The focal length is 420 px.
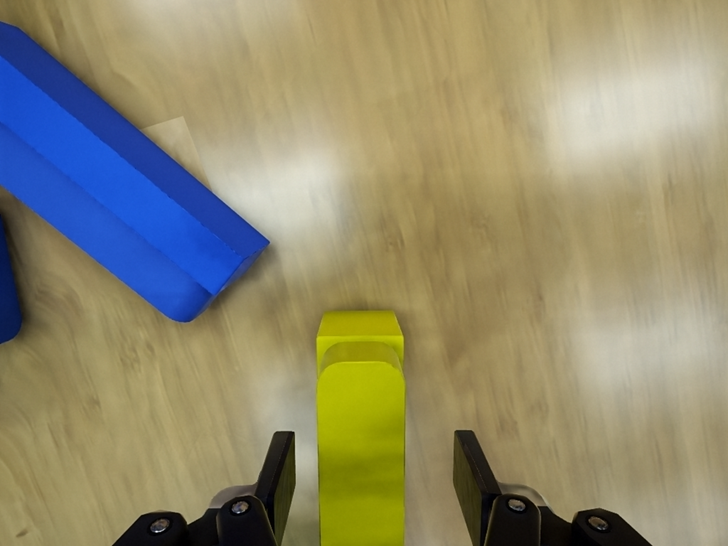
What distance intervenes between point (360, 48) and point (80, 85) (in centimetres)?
11.0

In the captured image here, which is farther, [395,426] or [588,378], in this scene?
[588,378]

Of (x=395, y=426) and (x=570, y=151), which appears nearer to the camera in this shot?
(x=395, y=426)

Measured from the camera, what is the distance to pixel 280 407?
19.2 cm

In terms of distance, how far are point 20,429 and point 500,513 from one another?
0.210m

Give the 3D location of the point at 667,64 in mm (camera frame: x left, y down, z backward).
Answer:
(-126, -87, -174)

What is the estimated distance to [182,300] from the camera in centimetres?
15.6

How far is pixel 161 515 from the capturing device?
10.5cm

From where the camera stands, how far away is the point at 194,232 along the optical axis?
146 mm

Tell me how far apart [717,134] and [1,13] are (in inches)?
11.73

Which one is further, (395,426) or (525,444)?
(525,444)

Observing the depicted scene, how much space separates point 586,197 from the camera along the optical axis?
0.181 meters

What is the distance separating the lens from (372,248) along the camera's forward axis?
0.598ft

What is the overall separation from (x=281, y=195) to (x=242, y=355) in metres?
0.074

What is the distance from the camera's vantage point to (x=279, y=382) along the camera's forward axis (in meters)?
0.191

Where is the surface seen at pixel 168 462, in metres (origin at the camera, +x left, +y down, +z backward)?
(0.092, 0.089, -0.195)

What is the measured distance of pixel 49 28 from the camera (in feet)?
0.546
